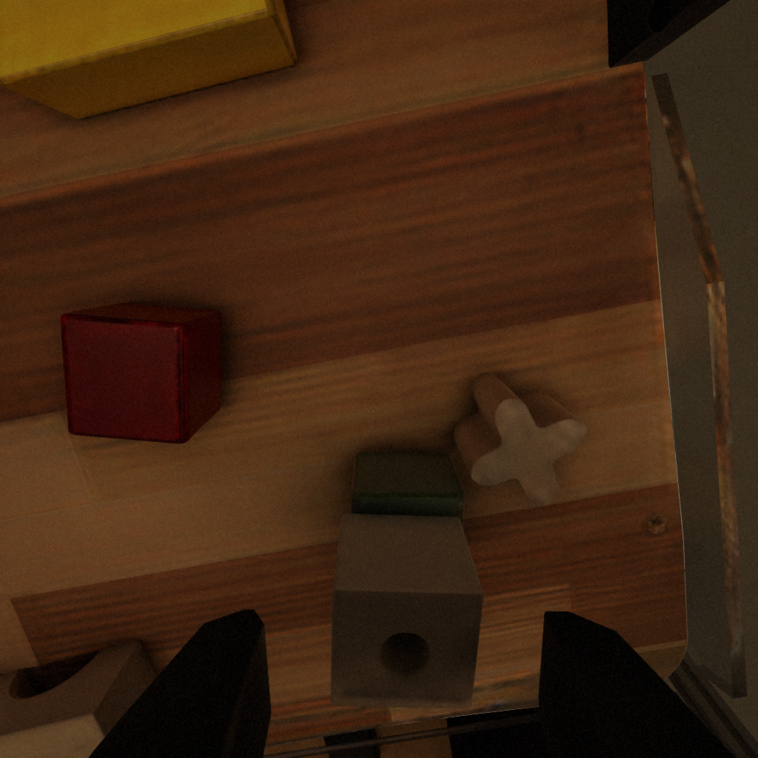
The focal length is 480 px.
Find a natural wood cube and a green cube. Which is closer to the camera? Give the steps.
Natural wood cube: pixel (417, 567), depth ~ 10.2 cm
Green cube: pixel (427, 479), depth ~ 13.1 cm
Comparison: 10.2 < 13.1
Closer to the camera: natural wood cube
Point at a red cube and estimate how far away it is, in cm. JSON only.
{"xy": [177, 381], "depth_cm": 11.4}
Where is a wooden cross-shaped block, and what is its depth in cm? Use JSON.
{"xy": [500, 437], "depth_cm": 12.0}
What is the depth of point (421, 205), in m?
0.133
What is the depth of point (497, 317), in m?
0.140
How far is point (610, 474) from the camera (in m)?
0.153
